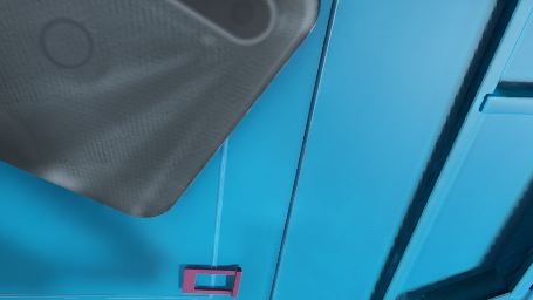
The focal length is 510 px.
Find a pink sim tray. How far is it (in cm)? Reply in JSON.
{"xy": [189, 281], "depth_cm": 16.7}
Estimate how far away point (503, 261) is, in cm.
16.7
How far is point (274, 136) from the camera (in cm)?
13.3
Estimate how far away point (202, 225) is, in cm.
15.4
